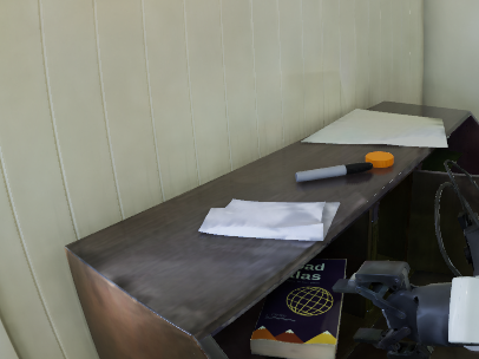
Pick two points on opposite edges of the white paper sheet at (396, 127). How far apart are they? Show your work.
True size ≈ 27.7 cm
Opposite edges: (327, 125), (444, 129)
Size in the image = √((444 - 327)² + (129 - 125)²) = 117 px
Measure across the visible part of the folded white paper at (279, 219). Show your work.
True size ≈ 17.7 cm
Opposite edges: (205, 218), (332, 221)
Size in the image = √((332 - 205)² + (221 - 218)²) = 127 px
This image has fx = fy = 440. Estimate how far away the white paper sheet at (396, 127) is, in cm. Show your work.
Distance = focal length · true size / size in the image = 440 · 27.7 / 117 = 104.2 cm
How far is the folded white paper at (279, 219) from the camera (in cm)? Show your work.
Distance = focal length · true size / size in the image = 440 · 17.7 / 127 = 61.3 cm
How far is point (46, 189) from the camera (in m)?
0.52
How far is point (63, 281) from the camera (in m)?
0.54
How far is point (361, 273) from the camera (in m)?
0.48
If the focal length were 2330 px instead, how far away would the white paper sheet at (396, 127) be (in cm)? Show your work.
Distance = focal length · true size / size in the image = 2330 · 27.7 / 117 = 551.6 cm
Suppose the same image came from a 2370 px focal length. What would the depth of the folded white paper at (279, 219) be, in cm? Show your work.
Distance = focal length · true size / size in the image = 2370 · 17.7 / 127 = 330.3 cm
